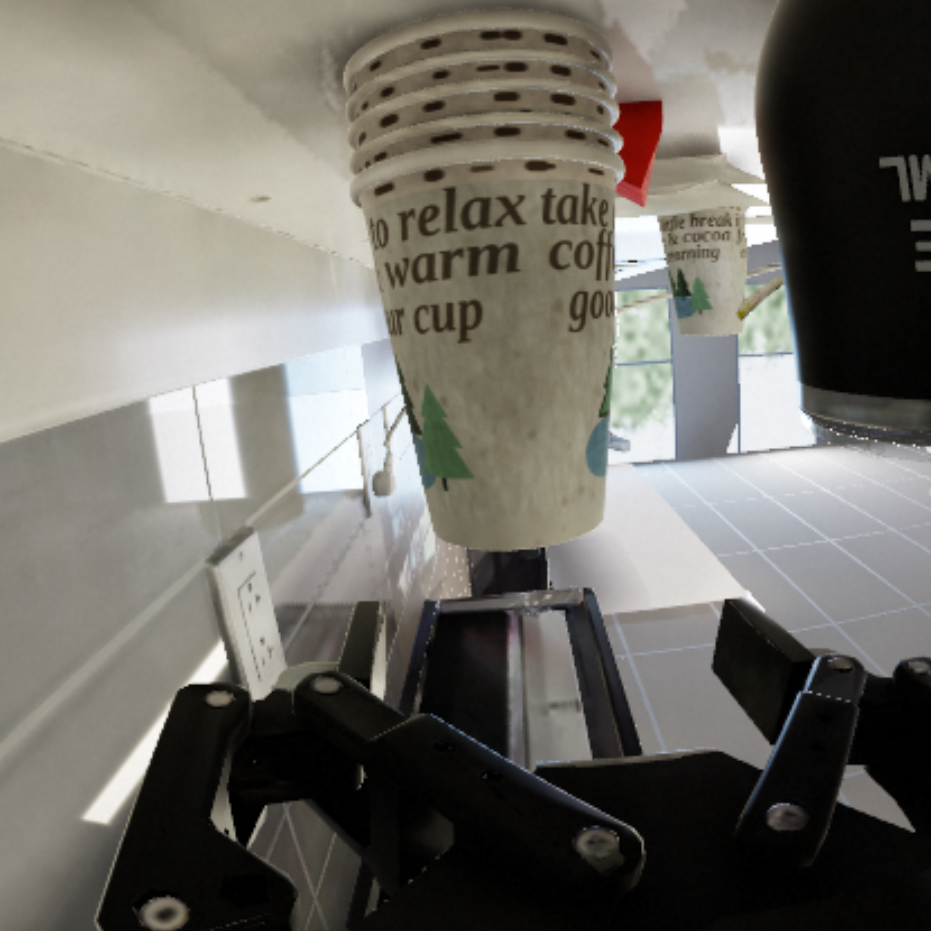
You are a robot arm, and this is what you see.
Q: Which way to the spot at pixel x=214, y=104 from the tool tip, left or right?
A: left
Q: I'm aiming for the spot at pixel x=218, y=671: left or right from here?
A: left
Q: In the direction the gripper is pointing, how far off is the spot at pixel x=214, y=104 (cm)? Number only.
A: 6
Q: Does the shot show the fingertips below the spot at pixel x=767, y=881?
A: no
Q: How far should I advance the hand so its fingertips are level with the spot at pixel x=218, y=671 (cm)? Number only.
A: 18
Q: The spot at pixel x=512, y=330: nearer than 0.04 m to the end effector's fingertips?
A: no
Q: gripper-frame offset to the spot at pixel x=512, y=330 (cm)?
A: left: 1 / up: 7 / forward: 2
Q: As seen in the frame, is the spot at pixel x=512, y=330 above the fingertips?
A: yes
